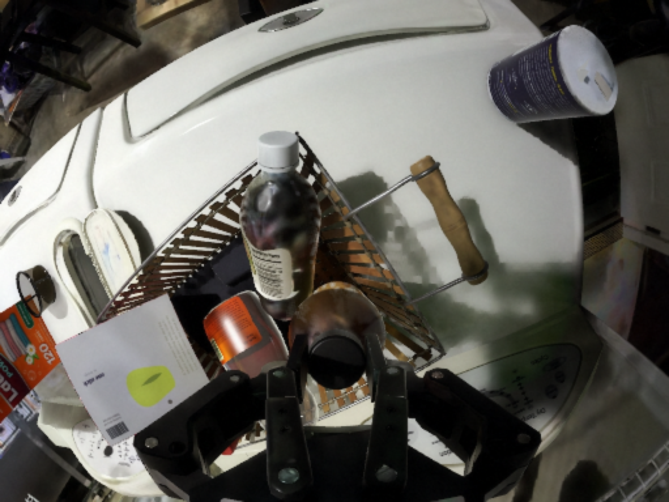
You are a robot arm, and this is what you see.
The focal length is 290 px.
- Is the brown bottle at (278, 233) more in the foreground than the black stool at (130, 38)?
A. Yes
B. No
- A
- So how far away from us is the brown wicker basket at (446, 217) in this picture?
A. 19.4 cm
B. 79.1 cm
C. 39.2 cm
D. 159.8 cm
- A
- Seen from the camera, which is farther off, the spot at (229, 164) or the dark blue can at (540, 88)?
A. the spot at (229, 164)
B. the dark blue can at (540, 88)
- A
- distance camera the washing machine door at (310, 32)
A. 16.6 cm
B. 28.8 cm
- B
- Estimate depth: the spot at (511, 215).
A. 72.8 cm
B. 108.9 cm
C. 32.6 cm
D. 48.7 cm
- C
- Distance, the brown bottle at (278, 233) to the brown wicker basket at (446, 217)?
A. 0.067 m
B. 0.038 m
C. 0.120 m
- C
